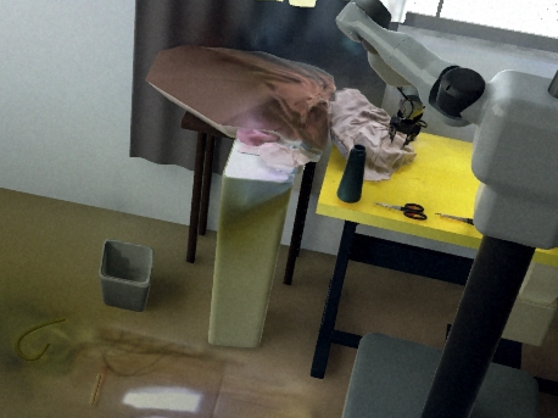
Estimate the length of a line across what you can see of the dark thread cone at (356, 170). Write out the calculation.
Physical size ≈ 17.9 cm
Opposite edges: (346, 202), (365, 146)
Size in the image = sqrt((365 - 346)^2 + (202 - 146)^2) = 59 px
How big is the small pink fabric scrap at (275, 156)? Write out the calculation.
Physical size ≈ 14.6 cm
Opposite edges: (258, 152), (304, 164)
Size in the image = sqrt((304 - 258)^2 + (164 - 152)^2) = 48 px
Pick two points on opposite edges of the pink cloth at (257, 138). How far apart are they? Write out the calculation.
Physical size ≈ 13.7 cm
Opposite edges: (236, 135), (279, 141)
Size in the image = sqrt((279 - 236)^2 + (141 - 135)^2) = 43 px
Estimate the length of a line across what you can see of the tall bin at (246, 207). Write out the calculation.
Physical size ≈ 19.6 cm
Opposite edges: (215, 260), (276, 265)
Size in the image = sqrt((276 - 215)^2 + (265 - 260)^2) = 61 px
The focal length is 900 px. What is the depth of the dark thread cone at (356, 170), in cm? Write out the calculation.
Distance from the camera = focal length * physical size / size in the image = 900 * 17.9 / 59 = 273.1 cm
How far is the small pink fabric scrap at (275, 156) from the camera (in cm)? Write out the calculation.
Distance from the camera = focal length * physical size / size in the image = 900 * 14.6 / 48 = 273.8 cm
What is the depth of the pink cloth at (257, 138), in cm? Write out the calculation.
Distance from the camera = focal length * physical size / size in the image = 900 * 13.7 / 43 = 286.7 cm
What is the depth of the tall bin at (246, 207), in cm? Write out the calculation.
Distance from the camera = focal length * physical size / size in the image = 900 * 19.6 / 61 = 289.2 cm
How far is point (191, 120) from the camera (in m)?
2.948
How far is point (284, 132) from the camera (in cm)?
282.1
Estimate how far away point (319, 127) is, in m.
2.839
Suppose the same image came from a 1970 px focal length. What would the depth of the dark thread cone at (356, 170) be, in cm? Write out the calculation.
Distance from the camera = focal length * physical size / size in the image = 1970 * 17.9 / 59 = 597.7 cm
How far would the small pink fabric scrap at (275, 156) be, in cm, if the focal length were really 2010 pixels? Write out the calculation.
Distance from the camera = focal length * physical size / size in the image = 2010 * 14.6 / 48 = 611.4 cm
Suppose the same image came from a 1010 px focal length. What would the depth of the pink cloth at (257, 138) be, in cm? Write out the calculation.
Distance from the camera = focal length * physical size / size in the image = 1010 * 13.7 / 43 = 321.8 cm
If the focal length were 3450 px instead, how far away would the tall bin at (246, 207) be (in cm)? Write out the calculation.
Distance from the camera = focal length * physical size / size in the image = 3450 * 19.6 / 61 = 1108.5 cm
